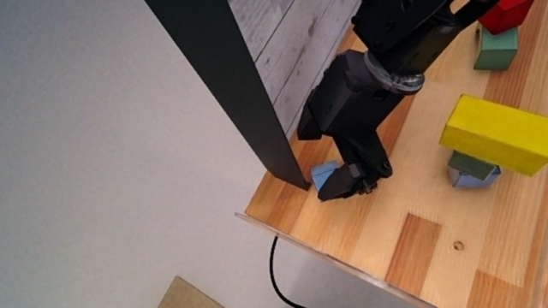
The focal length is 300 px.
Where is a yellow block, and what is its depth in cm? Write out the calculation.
Position in the image: (528, 134)
Edges: (489, 162), (509, 107)
Span in the image = sqrt((509 - 489)^2 + (162 - 107)^2) = 59 px
Actual span ≈ 3.9 cm
Distance = focal length * actual span / span in the image = 300 * 3.9 / 59 = 19.8 cm
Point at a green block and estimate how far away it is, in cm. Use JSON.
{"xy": [482, 170], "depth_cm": 22.4}
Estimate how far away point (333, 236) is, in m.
0.278
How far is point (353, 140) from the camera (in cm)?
19.9
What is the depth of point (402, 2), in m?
0.149
